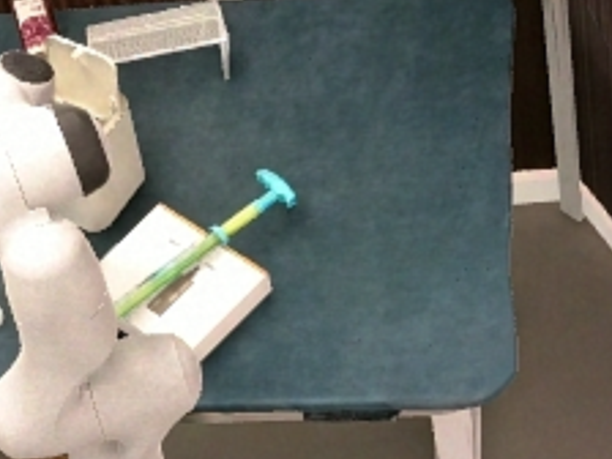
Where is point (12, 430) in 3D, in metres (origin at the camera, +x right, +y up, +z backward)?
(-0.337, -0.231, -3.237)

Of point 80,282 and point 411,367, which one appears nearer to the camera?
point 80,282

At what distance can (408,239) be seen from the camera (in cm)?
380.1

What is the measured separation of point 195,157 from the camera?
3.93 m

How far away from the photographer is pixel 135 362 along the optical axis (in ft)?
10.65

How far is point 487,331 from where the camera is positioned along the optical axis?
3694 mm

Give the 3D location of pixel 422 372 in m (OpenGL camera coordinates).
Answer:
(0.150, -0.186, -3.669)

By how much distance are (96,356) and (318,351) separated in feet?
1.99

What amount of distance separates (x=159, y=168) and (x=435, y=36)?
436mm

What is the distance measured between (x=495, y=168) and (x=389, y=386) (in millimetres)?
375

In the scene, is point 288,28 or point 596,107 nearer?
point 288,28

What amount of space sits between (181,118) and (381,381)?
1.777 feet

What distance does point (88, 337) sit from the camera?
10.267ft

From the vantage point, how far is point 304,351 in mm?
3714

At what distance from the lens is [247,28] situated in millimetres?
4064

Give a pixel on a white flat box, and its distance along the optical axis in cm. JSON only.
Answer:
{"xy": [214, 293], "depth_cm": 374.0}

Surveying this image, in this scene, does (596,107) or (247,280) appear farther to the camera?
(596,107)

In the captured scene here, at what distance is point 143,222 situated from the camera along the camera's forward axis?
12.555ft

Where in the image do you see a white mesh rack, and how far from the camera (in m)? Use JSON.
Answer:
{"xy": [124, 31], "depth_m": 4.040}
